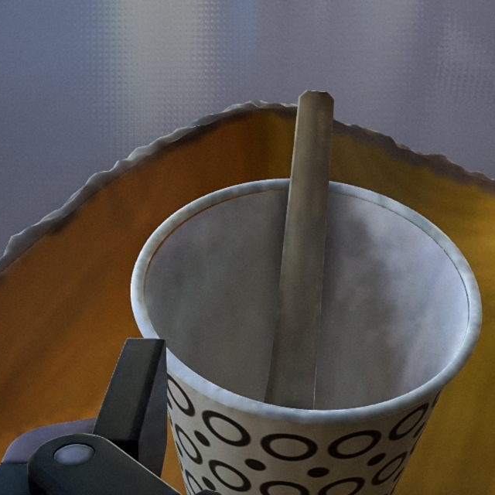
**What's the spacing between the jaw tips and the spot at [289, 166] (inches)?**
9.9 inches

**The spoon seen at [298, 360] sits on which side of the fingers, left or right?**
Left

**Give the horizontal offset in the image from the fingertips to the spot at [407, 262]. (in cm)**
Right by 1.8 centimeters

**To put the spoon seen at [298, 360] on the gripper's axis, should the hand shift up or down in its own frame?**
Down

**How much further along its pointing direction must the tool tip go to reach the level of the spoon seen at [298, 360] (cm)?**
7.9 centimeters

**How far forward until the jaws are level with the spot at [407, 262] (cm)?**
8.2 centimeters

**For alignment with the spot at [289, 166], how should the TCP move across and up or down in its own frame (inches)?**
Left by 0.4 inches; down by 0.6 inches

